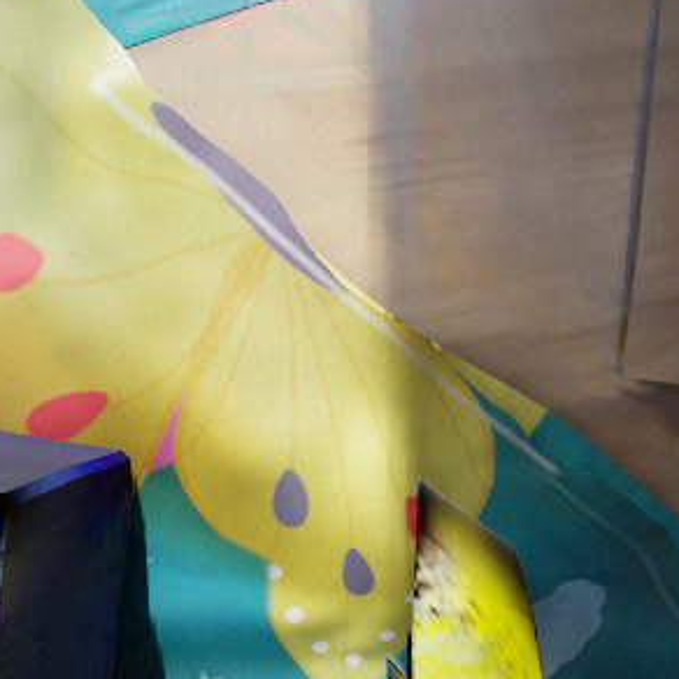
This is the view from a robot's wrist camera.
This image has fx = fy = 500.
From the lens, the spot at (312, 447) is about 20.0 centimetres away.
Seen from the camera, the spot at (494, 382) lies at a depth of 22.0 centimetres.
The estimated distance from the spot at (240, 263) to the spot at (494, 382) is 11.9 centimetres.
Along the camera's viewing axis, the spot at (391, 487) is 20.0 centimetres out.
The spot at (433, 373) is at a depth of 20.5 centimetres.
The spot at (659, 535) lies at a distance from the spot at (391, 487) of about 12.5 centimetres.
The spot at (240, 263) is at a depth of 20.7 centimetres.
